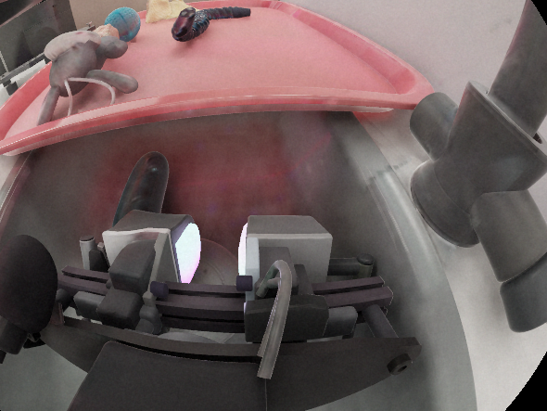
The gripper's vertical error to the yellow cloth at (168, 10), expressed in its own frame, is 9.1 inches up.
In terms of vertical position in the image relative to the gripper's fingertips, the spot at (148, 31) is further up.
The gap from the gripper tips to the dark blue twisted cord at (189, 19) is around 5.3 inches.
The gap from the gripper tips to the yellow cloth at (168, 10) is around 13.3 inches.
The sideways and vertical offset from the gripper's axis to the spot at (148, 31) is 4.4 inches to the left and 6.8 inches up.
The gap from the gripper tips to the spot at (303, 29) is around 9.0 inches.
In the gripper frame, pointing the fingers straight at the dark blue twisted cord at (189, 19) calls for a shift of 1.1 inches to the left and 4.7 inches up.
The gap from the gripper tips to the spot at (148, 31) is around 10.4 inches.
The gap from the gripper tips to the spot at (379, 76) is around 5.6 inches.
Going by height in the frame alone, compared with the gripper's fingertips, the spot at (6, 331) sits lower.
